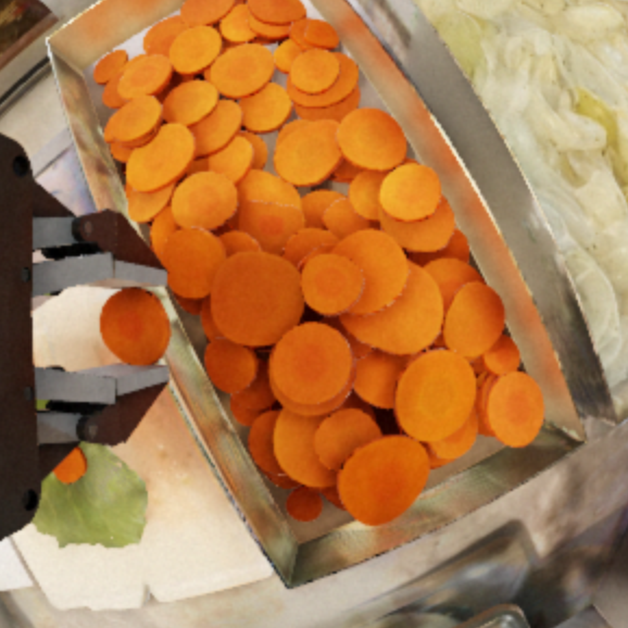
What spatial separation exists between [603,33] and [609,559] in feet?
1.18

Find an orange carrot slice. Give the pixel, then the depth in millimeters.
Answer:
(316, 363), 190 millimeters

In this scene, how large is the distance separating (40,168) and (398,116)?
24.4 cm

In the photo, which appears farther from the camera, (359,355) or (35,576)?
(35,576)

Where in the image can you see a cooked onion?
(603, 127)

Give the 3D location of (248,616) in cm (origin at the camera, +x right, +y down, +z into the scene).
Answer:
(-4.4, 20.0, 22.6)

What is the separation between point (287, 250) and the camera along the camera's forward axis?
0.679 feet

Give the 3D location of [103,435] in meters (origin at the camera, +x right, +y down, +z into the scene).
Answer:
(-0.066, 0.037, 0.115)

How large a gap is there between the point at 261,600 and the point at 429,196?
0.855 feet

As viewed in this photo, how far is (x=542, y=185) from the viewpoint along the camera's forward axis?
202mm

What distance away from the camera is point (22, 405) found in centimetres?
6.9

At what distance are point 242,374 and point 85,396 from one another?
0.340 ft

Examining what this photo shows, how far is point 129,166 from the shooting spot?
21.0 cm

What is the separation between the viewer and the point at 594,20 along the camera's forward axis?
0.622ft

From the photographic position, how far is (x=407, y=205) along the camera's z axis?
198 mm

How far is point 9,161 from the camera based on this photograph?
0.06 metres

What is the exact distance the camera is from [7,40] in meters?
0.98

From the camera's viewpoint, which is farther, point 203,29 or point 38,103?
point 38,103
